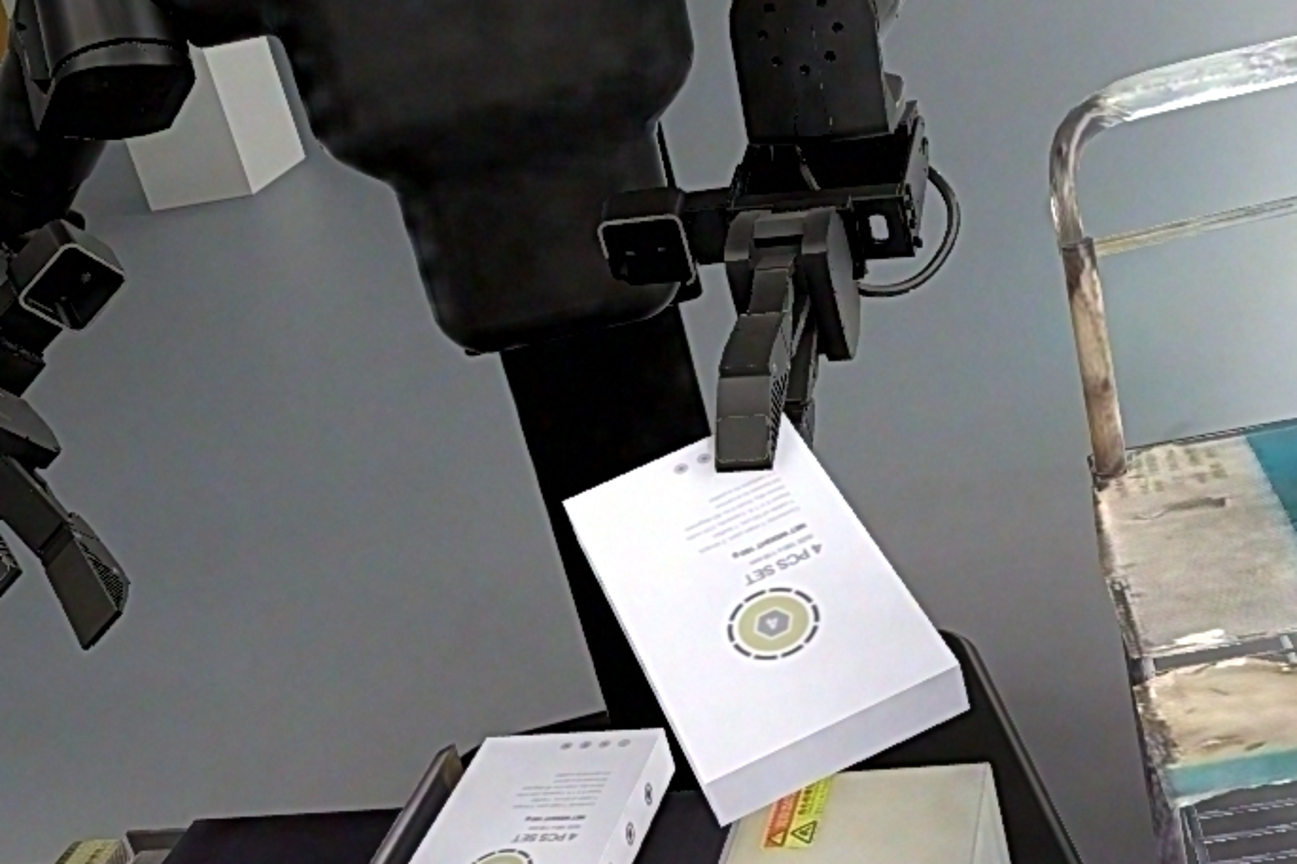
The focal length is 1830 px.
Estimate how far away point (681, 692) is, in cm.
75.9
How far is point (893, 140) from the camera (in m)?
0.998
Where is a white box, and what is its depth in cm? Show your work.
Position in the image: (753, 590)
Edge pixels: (642, 667), (878, 549)
Apparent span = sqrt((878 - 642)^2 + (667 - 549)^2) = 264 px
True span ≈ 11.4 cm
Depth = focal length * true span / apparent span = 1830 * 11.4 / 264 = 79.0 cm
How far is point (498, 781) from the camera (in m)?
1.043
